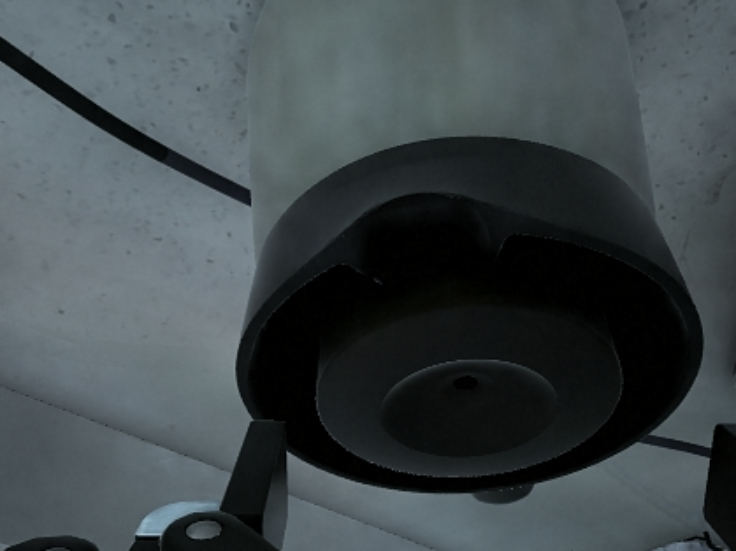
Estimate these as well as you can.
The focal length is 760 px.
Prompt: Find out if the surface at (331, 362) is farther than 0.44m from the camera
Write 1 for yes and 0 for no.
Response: 0

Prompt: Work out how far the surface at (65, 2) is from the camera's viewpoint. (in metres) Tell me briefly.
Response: Its depth is about 0.319m.

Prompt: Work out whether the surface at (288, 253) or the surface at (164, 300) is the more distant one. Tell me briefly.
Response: The surface at (164, 300) is deeper.

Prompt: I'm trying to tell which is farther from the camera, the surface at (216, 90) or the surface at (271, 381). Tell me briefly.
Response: the surface at (216, 90)

